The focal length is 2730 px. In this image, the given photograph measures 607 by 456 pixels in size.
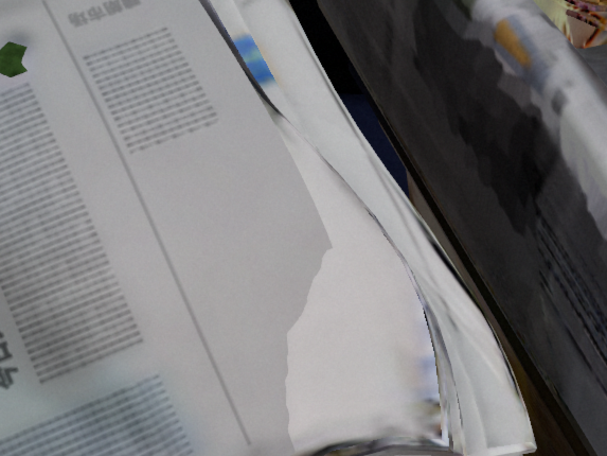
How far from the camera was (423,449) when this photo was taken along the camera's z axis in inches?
48.57

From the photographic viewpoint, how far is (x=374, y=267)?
49.33 inches

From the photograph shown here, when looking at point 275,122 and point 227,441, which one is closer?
point 227,441

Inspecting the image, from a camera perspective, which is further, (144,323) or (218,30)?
(218,30)

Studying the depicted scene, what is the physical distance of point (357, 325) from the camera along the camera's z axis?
124.0 cm

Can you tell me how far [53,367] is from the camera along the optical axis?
4.017 ft

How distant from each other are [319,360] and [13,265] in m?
0.148

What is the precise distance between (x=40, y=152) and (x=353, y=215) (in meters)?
0.151

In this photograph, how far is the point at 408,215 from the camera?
52.18 inches

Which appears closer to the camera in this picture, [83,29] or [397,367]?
[397,367]

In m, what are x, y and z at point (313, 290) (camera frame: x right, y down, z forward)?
(0.004, 0.028, 1.247)

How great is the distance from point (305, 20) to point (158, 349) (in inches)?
41.30

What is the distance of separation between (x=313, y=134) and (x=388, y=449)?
7.71 inches

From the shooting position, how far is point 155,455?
1.199 m

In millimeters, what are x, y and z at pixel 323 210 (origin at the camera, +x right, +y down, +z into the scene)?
(9, -8, 1267)

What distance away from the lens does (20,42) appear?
1.315 meters

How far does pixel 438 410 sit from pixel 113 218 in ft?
0.572

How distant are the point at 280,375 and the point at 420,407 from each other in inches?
2.58

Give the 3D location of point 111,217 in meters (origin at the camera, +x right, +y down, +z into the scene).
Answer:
(-0.089, -0.005, 1.263)

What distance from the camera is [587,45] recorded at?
1.524 m

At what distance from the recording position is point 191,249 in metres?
1.253
